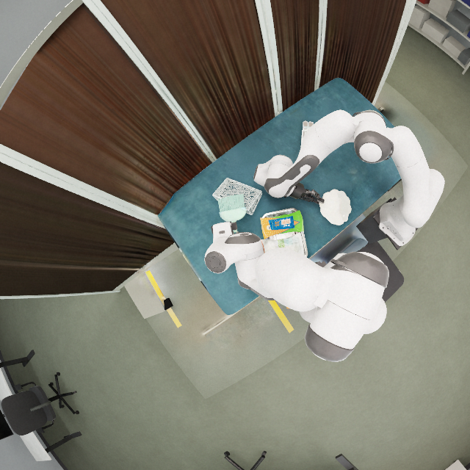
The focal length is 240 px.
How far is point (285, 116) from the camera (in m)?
1.189
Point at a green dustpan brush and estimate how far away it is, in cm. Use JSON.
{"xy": [233, 213], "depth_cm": 102.9}
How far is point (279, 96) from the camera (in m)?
1.077
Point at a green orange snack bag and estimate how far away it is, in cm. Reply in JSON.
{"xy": [299, 225], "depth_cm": 106.8}
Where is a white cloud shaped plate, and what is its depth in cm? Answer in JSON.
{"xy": [341, 211], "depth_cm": 103.4}
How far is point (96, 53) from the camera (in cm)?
48.8
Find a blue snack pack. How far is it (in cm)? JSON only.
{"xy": [279, 224], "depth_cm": 105.7}
